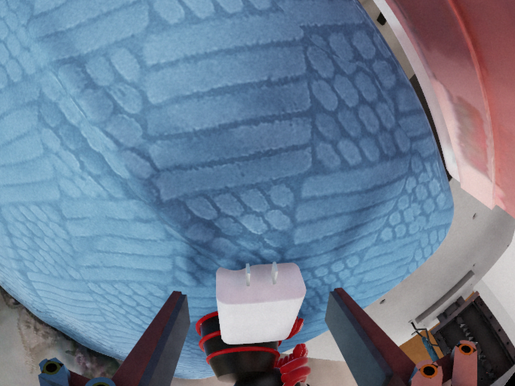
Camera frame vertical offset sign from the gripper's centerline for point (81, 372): Down
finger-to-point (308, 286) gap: 42 millimetres
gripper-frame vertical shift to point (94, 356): 153 millimetres down
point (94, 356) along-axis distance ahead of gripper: 58 millimetres
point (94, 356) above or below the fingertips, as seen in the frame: Below
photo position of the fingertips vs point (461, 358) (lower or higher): Higher
